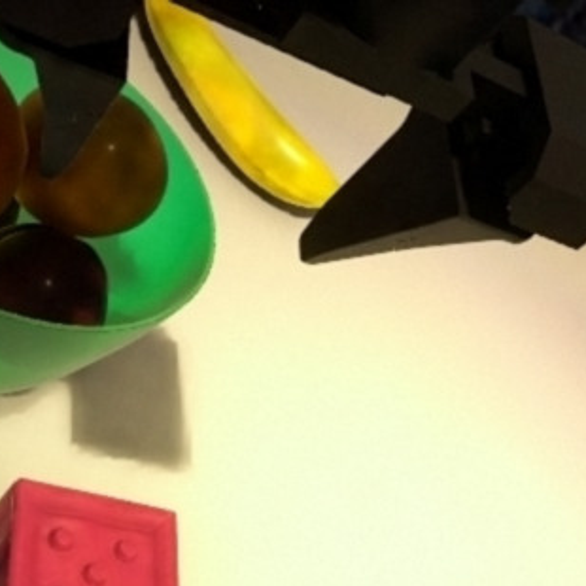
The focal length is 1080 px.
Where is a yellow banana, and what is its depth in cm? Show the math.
Pixel: (203, 55)
Edge pixels: (206, 126), (256, 84)
Span in pixels = √((256 - 206)² + (126 - 84)²) = 65 px
Physical span ≈ 3.5 cm
Distance from the camera = focal length × physical span / span in pixels = 1080 × 3.5 / 65 = 58.2 cm
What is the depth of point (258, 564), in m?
0.434
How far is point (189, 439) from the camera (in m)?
0.449
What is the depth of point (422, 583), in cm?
49.3
